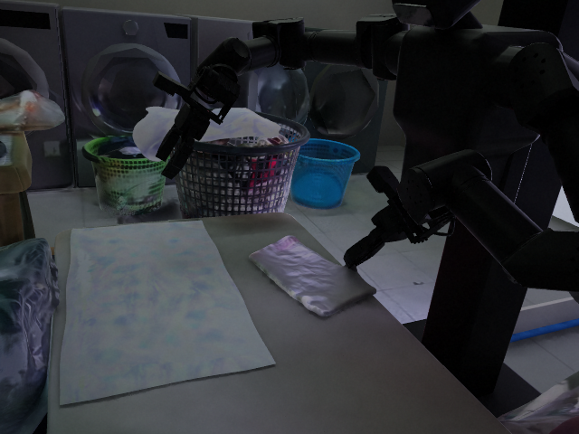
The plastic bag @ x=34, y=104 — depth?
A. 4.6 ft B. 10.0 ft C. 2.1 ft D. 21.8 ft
A. 4.6 ft
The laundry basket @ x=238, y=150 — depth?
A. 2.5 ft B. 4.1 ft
B. 4.1 ft
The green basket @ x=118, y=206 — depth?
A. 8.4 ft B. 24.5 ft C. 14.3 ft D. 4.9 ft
A. 8.4 ft
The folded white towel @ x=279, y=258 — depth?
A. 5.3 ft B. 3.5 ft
B. 3.5 ft
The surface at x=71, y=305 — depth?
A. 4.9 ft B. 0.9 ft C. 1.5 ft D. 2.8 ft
D. 2.8 ft
